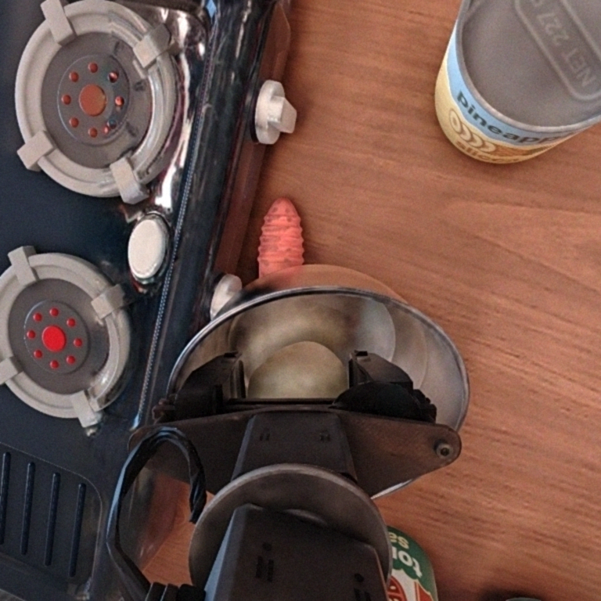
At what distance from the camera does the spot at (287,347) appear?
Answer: Somewhere near 17.8 cm.
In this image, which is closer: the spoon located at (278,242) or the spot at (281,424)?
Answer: The closer one is the spot at (281,424).
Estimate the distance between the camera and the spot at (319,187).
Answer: 20.3 cm.
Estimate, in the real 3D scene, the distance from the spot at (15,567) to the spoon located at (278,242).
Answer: 23.8 cm
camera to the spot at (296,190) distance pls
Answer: The depth is 20.5 cm.
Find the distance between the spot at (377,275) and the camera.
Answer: It's about 20.3 cm away.
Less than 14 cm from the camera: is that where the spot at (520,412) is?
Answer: no
